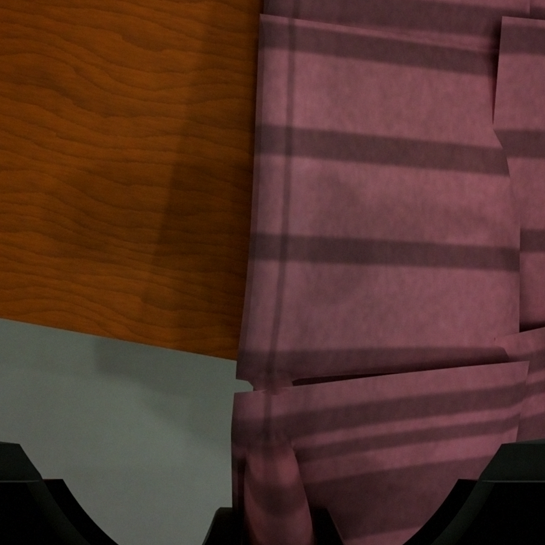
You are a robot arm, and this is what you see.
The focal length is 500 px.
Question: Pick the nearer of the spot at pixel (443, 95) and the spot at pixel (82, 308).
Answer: the spot at pixel (443, 95)

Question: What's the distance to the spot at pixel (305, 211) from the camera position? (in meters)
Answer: around 0.120 m

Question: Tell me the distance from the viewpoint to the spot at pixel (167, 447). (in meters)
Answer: around 0.291 m

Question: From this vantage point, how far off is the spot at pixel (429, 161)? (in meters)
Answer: around 0.128 m

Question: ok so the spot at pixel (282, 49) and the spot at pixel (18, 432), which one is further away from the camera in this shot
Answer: the spot at pixel (18, 432)

